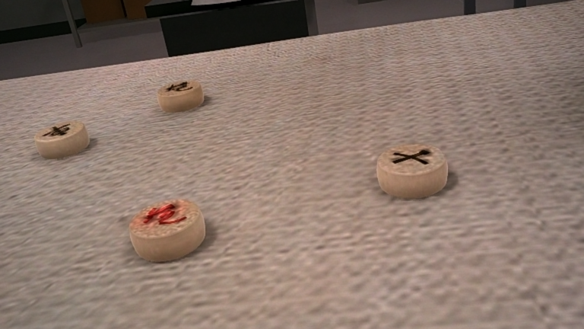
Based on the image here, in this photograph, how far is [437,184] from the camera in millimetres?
213

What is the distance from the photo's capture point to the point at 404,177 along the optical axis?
0.210m

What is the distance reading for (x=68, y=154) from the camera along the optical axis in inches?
11.65

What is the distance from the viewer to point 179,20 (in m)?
0.580

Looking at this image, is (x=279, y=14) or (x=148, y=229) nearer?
(x=148, y=229)

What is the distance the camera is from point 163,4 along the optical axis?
585 millimetres

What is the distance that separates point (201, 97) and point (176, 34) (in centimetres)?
27.4

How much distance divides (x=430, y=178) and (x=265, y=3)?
0.402 metres

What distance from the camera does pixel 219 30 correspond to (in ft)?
1.909

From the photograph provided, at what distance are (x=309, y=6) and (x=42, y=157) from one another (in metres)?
0.389

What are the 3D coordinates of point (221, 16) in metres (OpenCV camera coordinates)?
(-0.067, -0.140, 0.576)

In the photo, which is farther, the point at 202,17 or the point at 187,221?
the point at 202,17

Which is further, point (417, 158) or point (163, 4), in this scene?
point (163, 4)

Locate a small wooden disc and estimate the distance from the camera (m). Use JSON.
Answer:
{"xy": [428, 170], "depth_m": 0.210}

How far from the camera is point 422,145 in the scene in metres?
0.227

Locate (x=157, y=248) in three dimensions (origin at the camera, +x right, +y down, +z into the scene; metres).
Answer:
(-0.044, 0.027, 0.198)

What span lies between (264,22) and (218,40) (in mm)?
48

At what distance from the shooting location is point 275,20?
1.882 ft
